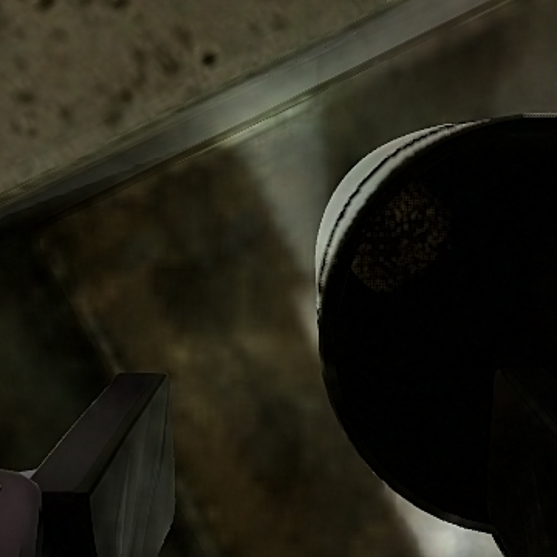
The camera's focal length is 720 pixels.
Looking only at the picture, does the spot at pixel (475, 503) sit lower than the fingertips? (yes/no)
yes
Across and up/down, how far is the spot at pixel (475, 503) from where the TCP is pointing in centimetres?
right by 3.3 centimeters and down by 3.4 centimeters
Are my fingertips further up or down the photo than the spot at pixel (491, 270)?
down
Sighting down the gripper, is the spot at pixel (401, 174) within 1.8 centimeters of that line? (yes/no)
no
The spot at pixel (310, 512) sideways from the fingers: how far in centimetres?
left by 0.2 centimeters
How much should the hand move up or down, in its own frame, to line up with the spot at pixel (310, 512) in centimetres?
down by 11.9 centimeters
